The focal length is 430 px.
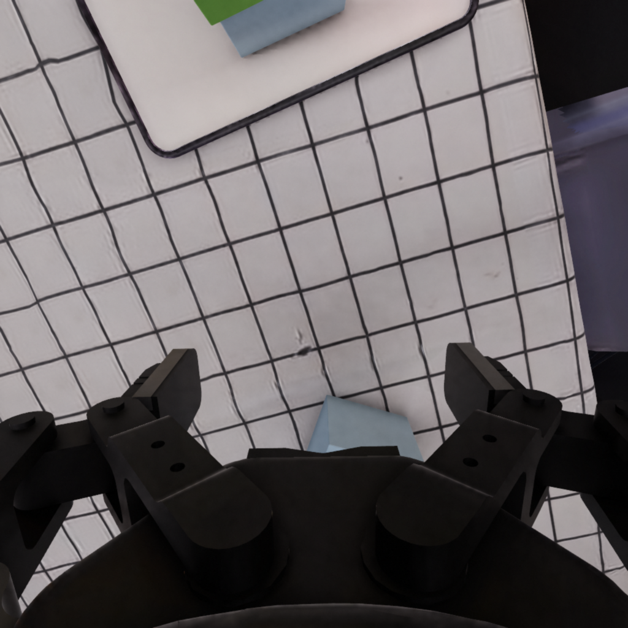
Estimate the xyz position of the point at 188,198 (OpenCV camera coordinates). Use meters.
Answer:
(-0.088, -0.081, 0.301)

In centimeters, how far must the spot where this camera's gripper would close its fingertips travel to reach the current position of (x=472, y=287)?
20.5

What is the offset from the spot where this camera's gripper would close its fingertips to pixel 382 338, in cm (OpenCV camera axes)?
(5.0, 0.1, 17.7)

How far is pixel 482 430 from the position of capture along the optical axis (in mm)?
82

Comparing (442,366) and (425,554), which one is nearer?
(425,554)

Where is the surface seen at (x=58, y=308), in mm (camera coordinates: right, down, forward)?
(-194, -4, 327)

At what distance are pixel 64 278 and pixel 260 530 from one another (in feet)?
1.058

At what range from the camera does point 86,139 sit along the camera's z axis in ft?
0.961

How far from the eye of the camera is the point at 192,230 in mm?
308

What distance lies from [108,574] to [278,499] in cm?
2.7

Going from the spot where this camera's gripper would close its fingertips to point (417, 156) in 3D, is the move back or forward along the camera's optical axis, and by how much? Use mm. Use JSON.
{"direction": "forward", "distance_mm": 138}

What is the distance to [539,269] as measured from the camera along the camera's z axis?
316 mm

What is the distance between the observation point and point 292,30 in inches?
10.39

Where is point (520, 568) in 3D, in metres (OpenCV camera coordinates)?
(0.029, 0.035, 0.060)

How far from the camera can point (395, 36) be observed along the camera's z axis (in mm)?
271

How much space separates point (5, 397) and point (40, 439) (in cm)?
32.2

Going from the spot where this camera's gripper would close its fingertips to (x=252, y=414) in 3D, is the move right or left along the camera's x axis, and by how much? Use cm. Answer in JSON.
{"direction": "left", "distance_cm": 5.2}

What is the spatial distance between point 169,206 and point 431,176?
184 mm

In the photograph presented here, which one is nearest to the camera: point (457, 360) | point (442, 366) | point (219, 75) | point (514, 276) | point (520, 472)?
point (520, 472)

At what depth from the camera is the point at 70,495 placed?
101 mm

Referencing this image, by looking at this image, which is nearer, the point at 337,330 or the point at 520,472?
the point at 520,472

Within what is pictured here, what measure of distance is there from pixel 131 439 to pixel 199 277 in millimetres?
248

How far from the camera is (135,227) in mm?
307

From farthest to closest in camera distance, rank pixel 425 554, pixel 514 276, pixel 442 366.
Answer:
pixel 442 366 > pixel 514 276 > pixel 425 554

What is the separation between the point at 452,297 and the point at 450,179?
85 mm

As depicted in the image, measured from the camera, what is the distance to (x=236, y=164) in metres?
0.293

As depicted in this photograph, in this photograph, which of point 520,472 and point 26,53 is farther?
point 26,53
